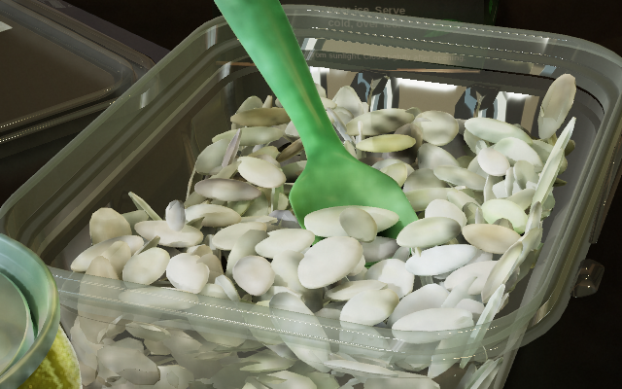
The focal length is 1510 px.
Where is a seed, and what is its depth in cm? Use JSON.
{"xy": [371, 311], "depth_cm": 35.9}
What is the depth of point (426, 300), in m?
0.362
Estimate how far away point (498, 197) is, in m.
0.438
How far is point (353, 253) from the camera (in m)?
0.381
